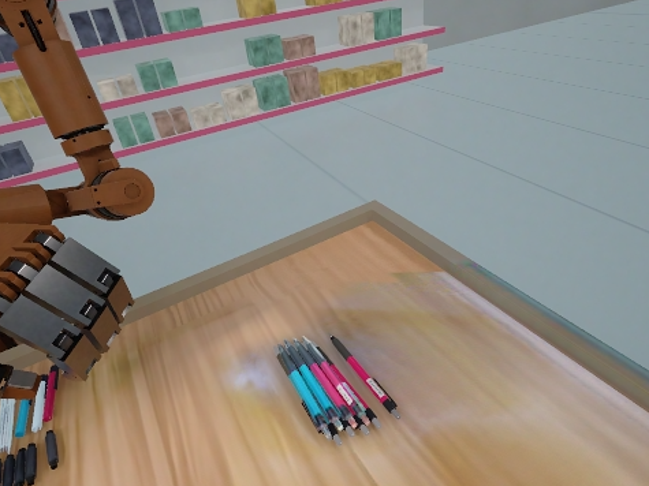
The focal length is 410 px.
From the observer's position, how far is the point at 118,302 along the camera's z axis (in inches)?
18.82

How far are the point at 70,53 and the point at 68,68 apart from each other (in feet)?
0.08

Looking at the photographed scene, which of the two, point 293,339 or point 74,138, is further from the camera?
point 74,138

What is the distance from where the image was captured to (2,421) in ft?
1.60

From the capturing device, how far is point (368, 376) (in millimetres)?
479

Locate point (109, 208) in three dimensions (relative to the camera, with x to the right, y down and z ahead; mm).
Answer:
(-323, -52, 613)

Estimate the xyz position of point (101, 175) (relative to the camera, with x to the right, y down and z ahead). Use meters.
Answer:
(-0.343, -0.104, 0.626)

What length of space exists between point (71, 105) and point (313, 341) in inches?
19.20

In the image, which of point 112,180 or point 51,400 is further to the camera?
point 112,180

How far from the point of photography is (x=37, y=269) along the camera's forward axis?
0.41 meters

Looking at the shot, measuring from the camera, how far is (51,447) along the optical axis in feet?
1.46

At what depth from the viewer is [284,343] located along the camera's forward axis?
527 mm

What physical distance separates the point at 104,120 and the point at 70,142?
0.198ft

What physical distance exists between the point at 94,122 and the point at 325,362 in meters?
0.49

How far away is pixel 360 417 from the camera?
43.6 centimetres

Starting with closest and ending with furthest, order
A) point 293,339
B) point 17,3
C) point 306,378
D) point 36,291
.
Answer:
point 36,291 < point 306,378 < point 293,339 < point 17,3

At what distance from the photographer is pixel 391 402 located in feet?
1.48
